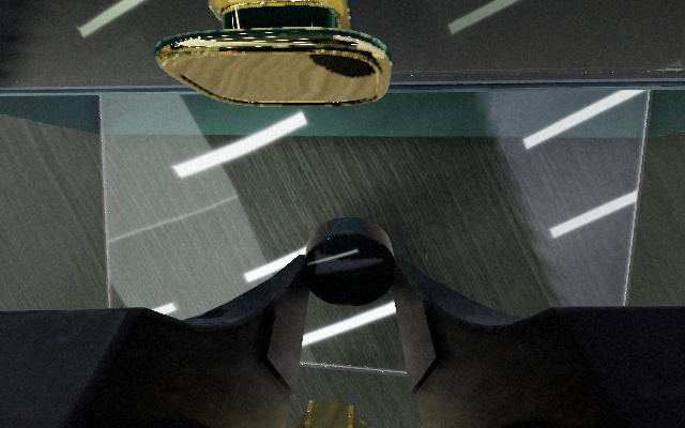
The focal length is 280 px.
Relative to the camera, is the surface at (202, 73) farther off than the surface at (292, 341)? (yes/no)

no

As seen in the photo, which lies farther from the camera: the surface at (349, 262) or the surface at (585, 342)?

the surface at (349, 262)

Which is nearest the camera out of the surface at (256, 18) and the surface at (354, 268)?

the surface at (256, 18)

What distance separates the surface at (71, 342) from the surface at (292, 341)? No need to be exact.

roughly 3 in

